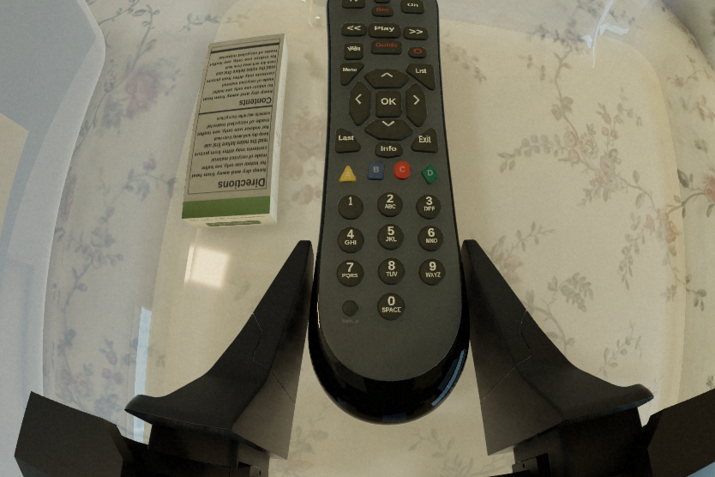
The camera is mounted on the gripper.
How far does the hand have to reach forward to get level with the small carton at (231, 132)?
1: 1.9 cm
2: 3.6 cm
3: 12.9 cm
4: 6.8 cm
4: 6.8 cm
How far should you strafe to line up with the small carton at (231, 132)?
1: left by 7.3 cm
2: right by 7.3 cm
1: left by 7.3 cm
